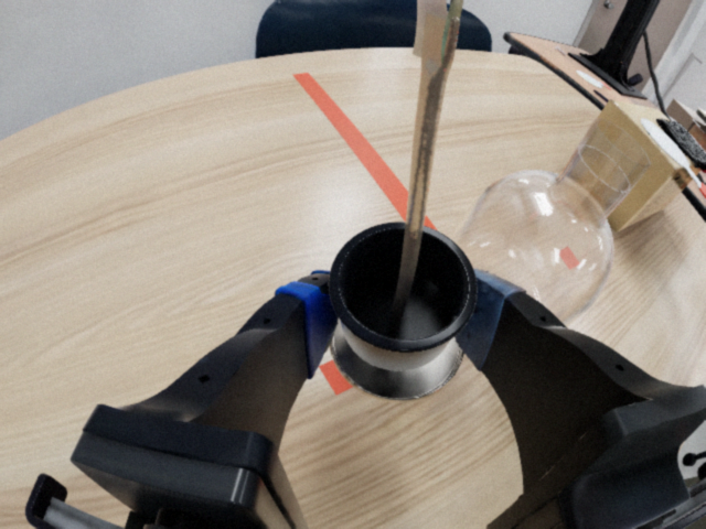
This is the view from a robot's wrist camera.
From the viewpoint of this photo, the white round paddle seen at <666, 142> is 0.239 m away.
The black fur cloth seen at <698, 160> appears at a camera distance of 0.238 m.
The segment joining the white round paddle seen at <666, 142> and the black fur cloth seen at <698, 160> has a length of 0.062 m.
The point at <231, 84> is at a depth of 0.342 m.
The point at <194, 352> sits 0.181 m from the camera.
The offset in depth of the point at <244, 79> relative to the point at <77, 201> is 0.124 m.
